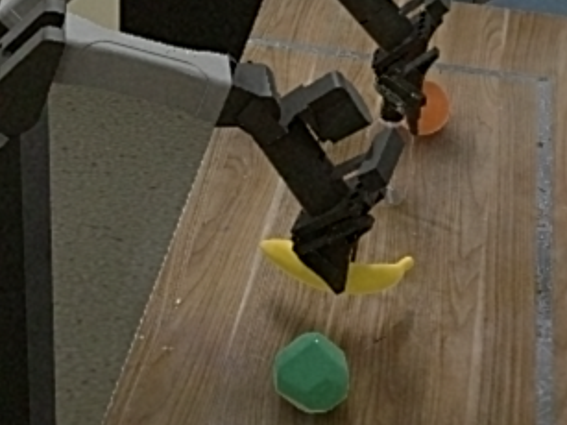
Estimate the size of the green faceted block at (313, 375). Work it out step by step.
Real size ≈ 8.0 cm
Edges: (289, 345), (336, 404)
Size in pixels = √((336 - 289)² + (404 - 345)²) = 75 px
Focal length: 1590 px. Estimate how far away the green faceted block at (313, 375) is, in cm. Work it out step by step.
Distance from the camera = focal length · real size / size in pixels = 1590 · 8.0 / 75 = 169.6 cm
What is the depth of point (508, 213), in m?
2.081
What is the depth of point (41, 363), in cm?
245.4
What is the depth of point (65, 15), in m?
1.649
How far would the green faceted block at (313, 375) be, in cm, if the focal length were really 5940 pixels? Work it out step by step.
Distance from the camera = focal length · real size / size in pixels = 5940 · 8.0 / 75 = 633.6 cm
